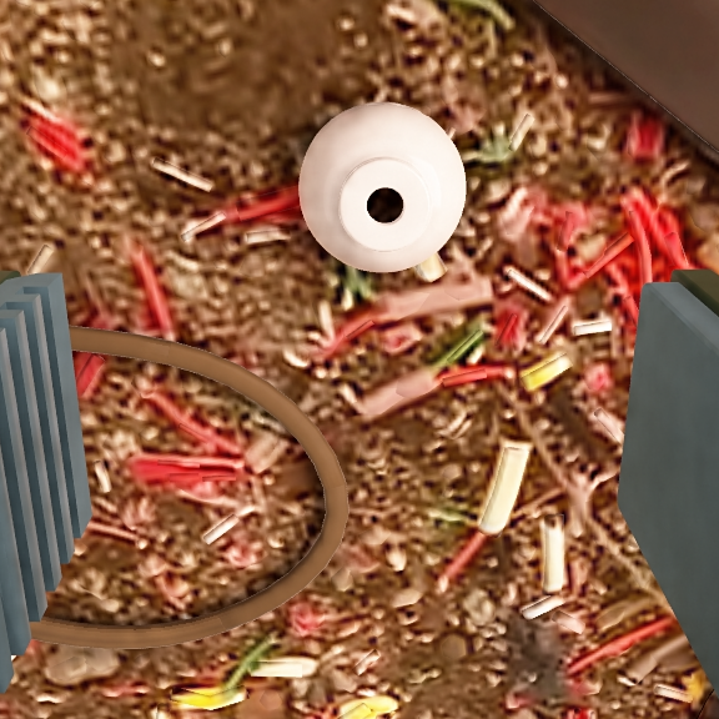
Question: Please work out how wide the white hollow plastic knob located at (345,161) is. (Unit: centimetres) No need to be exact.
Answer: I'd estimate 3 centimetres.

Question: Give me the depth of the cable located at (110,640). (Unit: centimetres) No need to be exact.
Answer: Estimated at 23 centimetres.

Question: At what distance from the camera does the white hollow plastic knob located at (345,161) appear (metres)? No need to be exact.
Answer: Looks like 0.18 metres.

